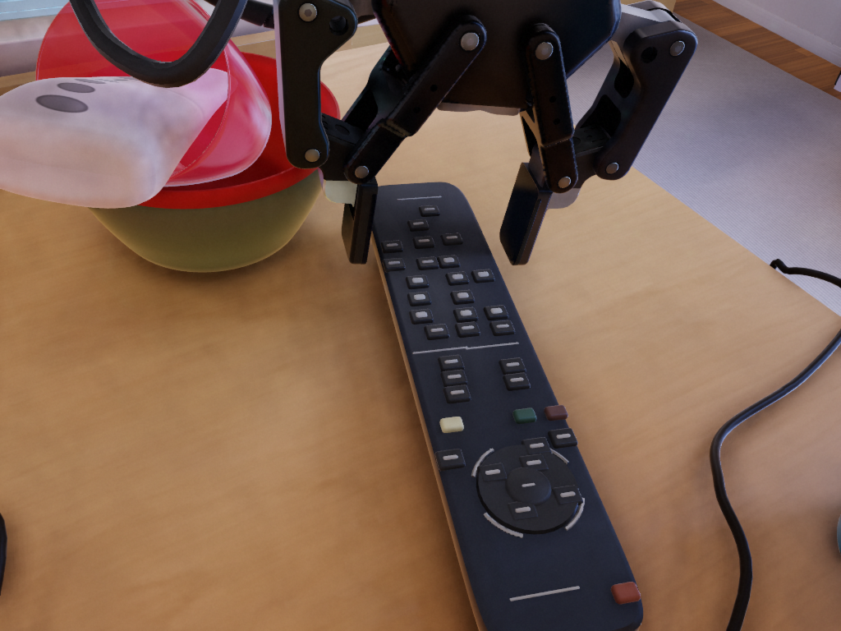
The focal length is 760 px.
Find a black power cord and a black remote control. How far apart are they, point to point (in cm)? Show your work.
Black power cord: at (720, 495), depth ≈ 24.1 cm
Black remote control: at (517, 457), depth ≈ 23.4 cm
Gap across the image ≈ 6.7 cm
Depth gap = 24.1 - 23.4 = 0.7 cm
Total distance = sqrt(gap across the image^2 + depth gap^2) = sqrt(6.7^2 + 0.7^2) = 6.7 cm
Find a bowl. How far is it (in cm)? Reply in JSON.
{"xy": [245, 244], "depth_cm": 31.0}
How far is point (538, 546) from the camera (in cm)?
21.3
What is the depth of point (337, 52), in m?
0.49
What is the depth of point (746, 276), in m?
0.35
